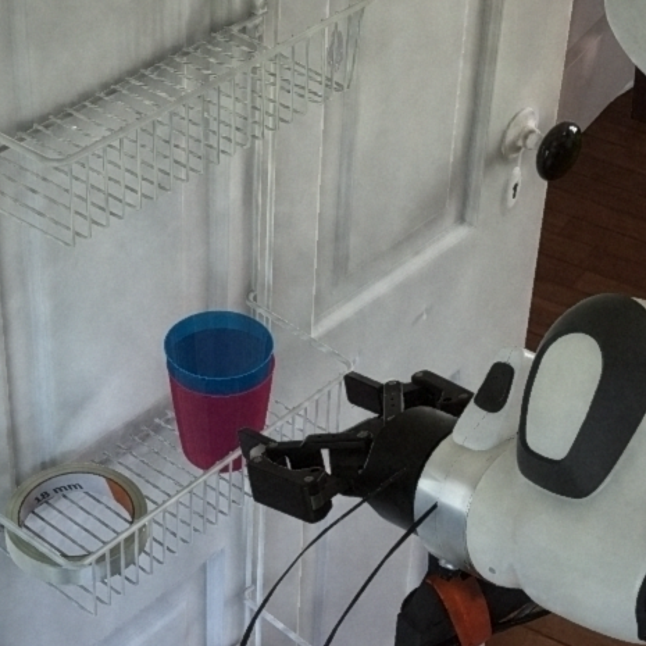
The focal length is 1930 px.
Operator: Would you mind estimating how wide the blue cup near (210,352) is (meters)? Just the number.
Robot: 0.08
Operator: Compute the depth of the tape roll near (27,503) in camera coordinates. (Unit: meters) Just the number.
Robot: 1.35
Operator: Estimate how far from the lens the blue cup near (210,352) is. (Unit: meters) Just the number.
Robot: 1.39
